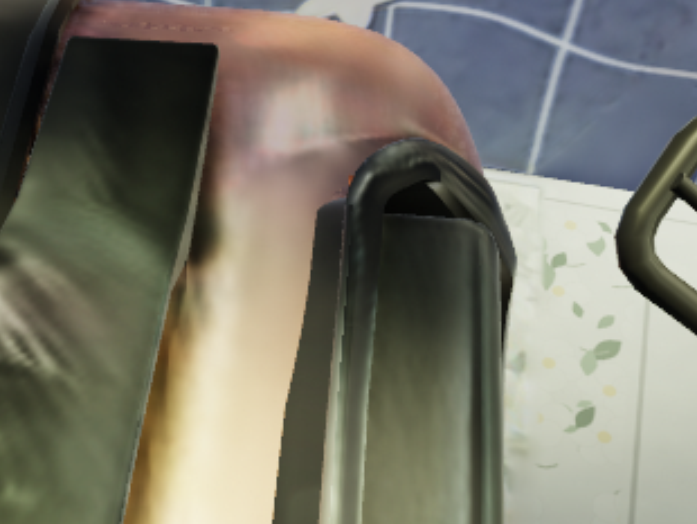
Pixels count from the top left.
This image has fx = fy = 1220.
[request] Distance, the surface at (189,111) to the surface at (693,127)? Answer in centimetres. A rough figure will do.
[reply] About 11 cm apart.
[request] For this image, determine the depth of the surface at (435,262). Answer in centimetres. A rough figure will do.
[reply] Around 19 cm.
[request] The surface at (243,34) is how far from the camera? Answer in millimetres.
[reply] Roughly 225 mm.
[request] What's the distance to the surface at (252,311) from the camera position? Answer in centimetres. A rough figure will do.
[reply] Looks like 18 cm.
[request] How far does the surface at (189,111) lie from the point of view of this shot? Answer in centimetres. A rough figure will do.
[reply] It's 20 cm away.
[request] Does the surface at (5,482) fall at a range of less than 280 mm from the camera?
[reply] yes
